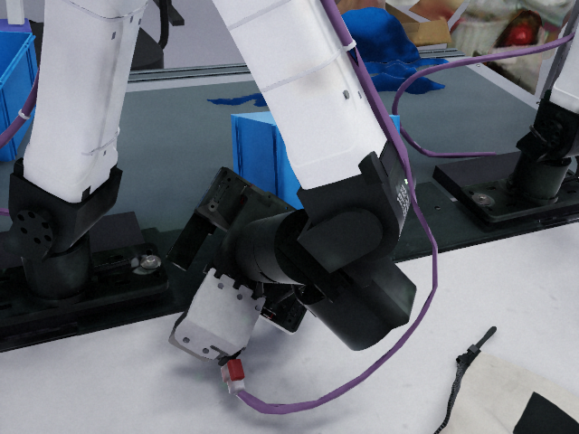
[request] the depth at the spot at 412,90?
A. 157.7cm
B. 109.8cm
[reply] B. 109.8cm
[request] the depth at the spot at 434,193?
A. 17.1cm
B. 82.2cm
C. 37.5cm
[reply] B. 82.2cm
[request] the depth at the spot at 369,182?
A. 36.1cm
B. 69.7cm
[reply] A. 36.1cm
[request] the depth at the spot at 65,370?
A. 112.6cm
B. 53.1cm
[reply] B. 53.1cm
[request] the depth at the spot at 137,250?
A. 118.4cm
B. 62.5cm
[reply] B. 62.5cm
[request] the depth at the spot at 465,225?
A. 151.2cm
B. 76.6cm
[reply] B. 76.6cm
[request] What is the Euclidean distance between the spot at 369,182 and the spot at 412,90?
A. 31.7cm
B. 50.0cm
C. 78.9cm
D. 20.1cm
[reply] C. 78.9cm
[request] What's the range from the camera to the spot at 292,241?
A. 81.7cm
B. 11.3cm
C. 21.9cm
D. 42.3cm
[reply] D. 42.3cm
